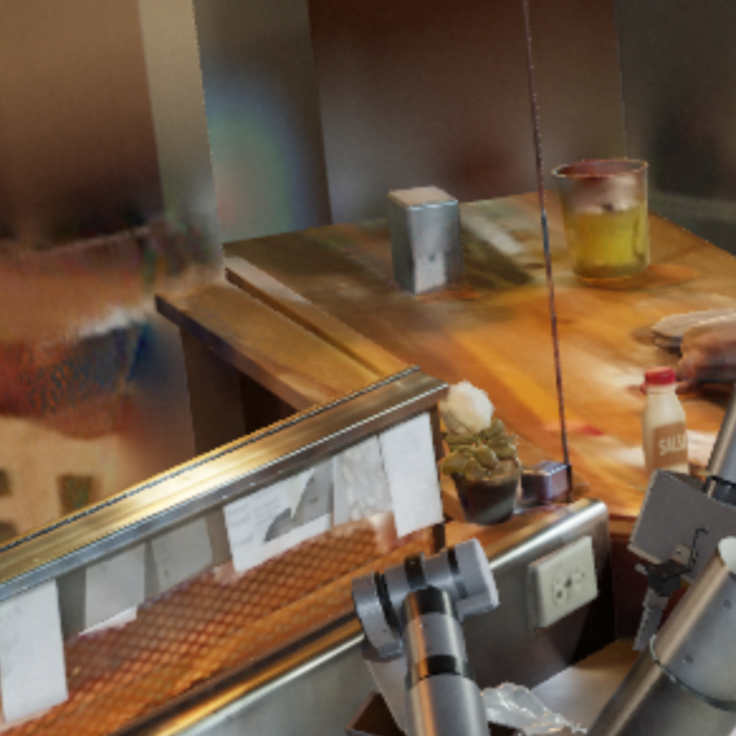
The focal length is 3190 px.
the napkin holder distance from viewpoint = 4.73 metres
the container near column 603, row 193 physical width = 0.13 metres
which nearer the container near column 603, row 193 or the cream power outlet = The cream power outlet
